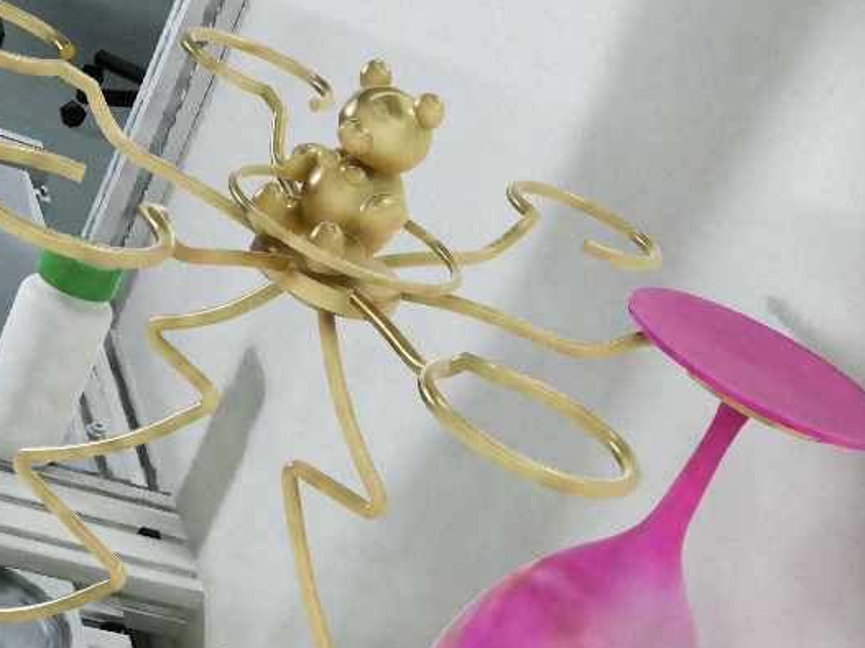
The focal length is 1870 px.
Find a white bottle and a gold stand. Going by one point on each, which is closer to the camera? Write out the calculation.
White bottle: pixel (48, 372), depth: about 91.8 cm
Gold stand: pixel (364, 193), depth: about 45.3 cm
Comparison: 45.3 < 91.8
Answer: gold stand
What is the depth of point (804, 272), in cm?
54.3
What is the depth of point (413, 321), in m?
0.772
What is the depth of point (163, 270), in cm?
109.7
